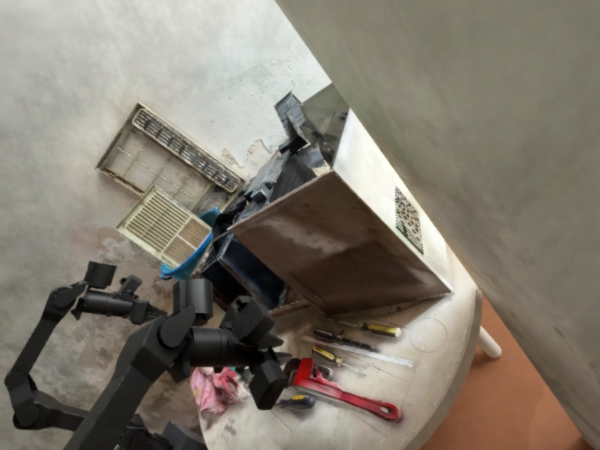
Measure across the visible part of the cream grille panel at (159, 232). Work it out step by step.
True size ≈ 21.5 cm
Edge pixels: (146, 251), (181, 205)
Size in the image = √((181 - 146)² + (251 - 205)²) = 58 px
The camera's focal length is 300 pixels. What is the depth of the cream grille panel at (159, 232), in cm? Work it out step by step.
Depth = focal length · true size / size in the image = 300 · 21.5 / 58 = 111.2 cm
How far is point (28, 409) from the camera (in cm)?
66.8
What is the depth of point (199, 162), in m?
1.130
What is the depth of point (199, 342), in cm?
44.2
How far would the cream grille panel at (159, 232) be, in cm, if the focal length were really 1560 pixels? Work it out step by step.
Depth = focal length · true size / size in the image = 1560 · 21.5 / 58 = 578.3 cm
